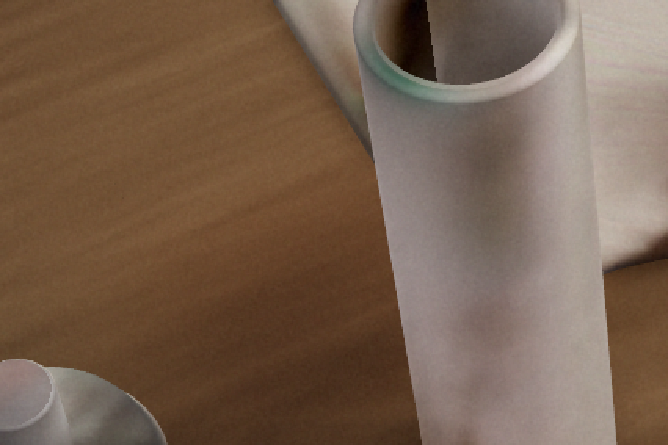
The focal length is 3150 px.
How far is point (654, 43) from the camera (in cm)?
99.8
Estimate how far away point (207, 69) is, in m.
1.011
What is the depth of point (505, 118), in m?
0.742
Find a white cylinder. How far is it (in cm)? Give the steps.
Pixel: (486, 267)
Opposite edges: (395, 284), (602, 267)
Apparent size = √((602 - 395)² + (284 - 267)²) = 208 px
True size ≈ 5.4 cm
Distance from the camera = focal length · true size / apparent size = 3150 · 5.4 / 208 = 81.8 cm
